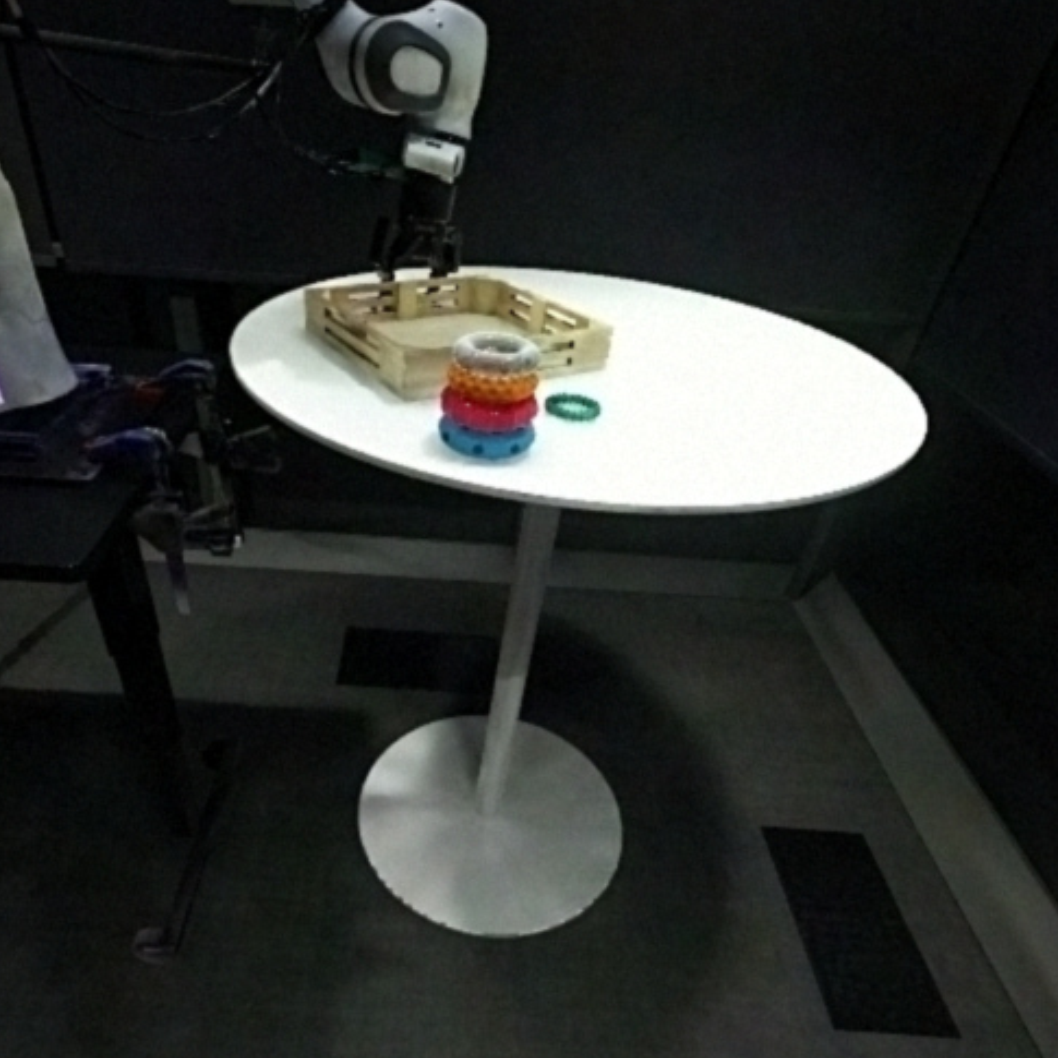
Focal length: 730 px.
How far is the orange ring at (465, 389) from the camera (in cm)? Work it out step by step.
True span ~ 8.5 cm
Opposite edges: (447, 380), (536, 389)
Span in pixels = sqrt((536 - 447)**2 + (389 - 380)**2) = 89 px
Depth = focal length * true span / span in pixels = 730 * 8.5 / 89 = 69.7 cm
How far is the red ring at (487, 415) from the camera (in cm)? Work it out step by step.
True span ~ 9.2 cm
Opposite edges: (440, 406), (536, 414)
Span in pixels = sqrt((536 - 440)**2 + (414 - 406)**2) = 96 px
Depth = focal length * true span / span in pixels = 730 * 9.2 / 96 = 70.0 cm
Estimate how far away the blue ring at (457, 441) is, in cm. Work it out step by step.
True span ~ 9.2 cm
Opposite edges: (441, 435), (534, 442)
Span in pixels = sqrt((534 - 441)**2 + (442 - 435)**2) = 93 px
Depth = focal length * true span / span in pixels = 730 * 9.2 / 93 = 72.2 cm
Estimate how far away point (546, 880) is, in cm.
154.2
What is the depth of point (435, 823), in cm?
163.7
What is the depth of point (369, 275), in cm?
127.1
